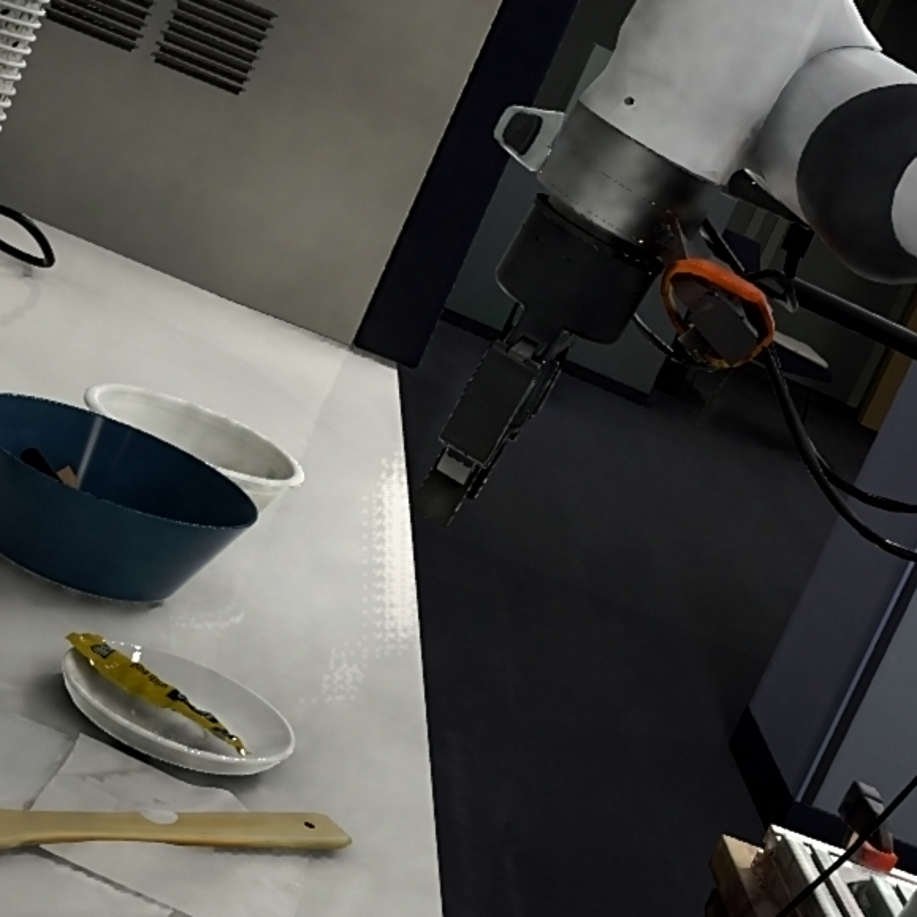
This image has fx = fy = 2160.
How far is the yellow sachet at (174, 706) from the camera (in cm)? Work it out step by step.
True size ≈ 10.7 cm
Edge pixels: (70, 633), (244, 755)
Apparent size = √((244 − 70)² + (755 − 633)²) = 213 px
Depth = focal length × true size / apparent size = 2160 × 10.7 / 213 = 108.5 cm
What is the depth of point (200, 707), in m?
1.106
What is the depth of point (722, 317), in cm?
107.2
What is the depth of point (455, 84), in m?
2.215
